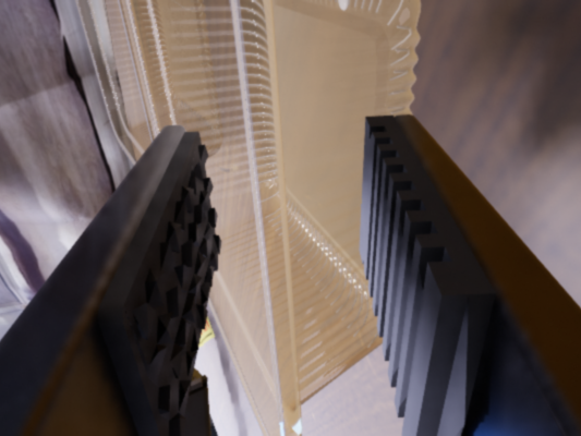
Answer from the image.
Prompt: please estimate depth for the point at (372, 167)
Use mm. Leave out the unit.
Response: 62

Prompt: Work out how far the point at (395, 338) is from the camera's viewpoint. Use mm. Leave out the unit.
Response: 52

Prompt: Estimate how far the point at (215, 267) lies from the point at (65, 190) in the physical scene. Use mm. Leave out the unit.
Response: 703

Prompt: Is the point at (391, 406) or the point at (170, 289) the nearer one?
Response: point at (170, 289)

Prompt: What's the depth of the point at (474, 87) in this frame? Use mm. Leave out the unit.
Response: 88

